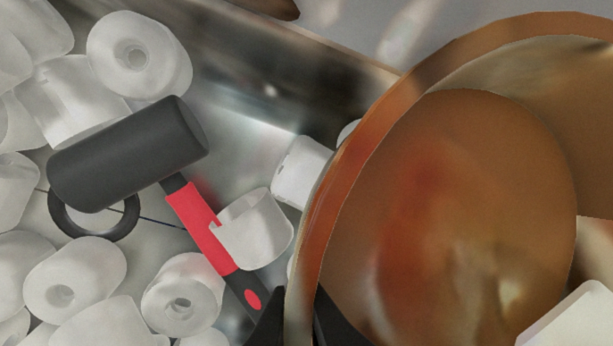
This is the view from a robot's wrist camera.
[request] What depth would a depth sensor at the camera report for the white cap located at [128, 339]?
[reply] 8.2 in
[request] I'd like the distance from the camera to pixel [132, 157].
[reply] 8.0 in
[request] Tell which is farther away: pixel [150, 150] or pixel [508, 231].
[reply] pixel [150, 150]
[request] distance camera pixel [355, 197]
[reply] 5.4 in
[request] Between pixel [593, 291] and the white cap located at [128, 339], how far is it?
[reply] 10.5 in
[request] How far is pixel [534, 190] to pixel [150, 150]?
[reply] 9.3 in
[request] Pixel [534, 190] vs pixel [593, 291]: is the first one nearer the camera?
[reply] no
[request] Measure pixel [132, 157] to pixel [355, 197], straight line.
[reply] 6.3 in
